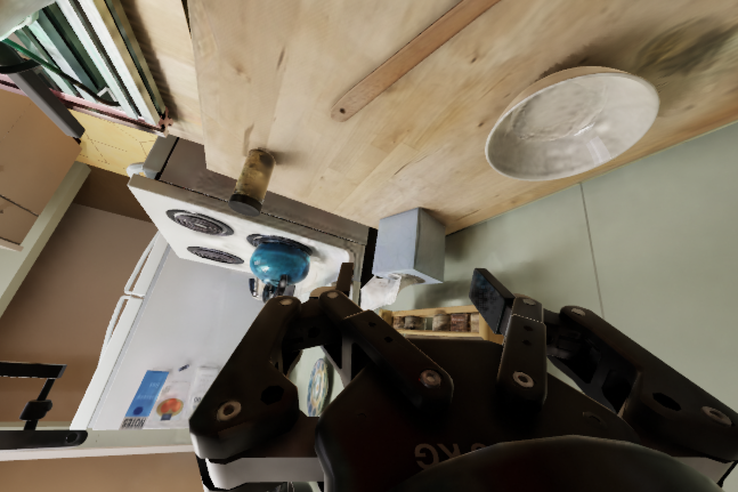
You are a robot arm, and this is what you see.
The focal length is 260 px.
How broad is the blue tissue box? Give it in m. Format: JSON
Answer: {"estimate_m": 0.153}
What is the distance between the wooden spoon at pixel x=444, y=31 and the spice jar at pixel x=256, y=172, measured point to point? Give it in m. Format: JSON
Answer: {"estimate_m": 0.317}
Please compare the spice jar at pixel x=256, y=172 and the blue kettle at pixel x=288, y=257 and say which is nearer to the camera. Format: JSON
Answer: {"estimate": "spice jar"}
